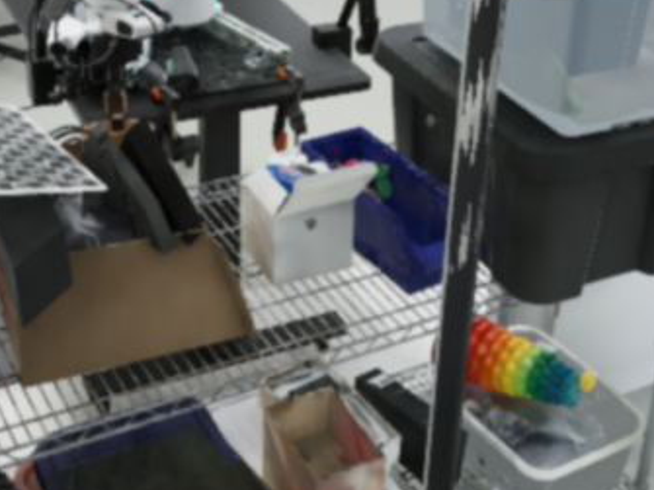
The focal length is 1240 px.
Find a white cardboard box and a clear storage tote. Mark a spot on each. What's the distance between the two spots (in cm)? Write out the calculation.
White cardboard box: pixel (270, 243), depth ≈ 194.6 cm
Clear storage tote: pixel (621, 51), depth ≈ 181.5 cm
Offset in the image plane ≈ 60.9 cm
Depth offset = 194.6 − 181.5 = 13.1 cm
Straight-line distance = √(offset in the image plane² + depth offset²) = √(60.9² + 13.1²) = 62.3 cm
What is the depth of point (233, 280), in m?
1.76
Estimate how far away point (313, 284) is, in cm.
327.4
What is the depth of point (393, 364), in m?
3.00
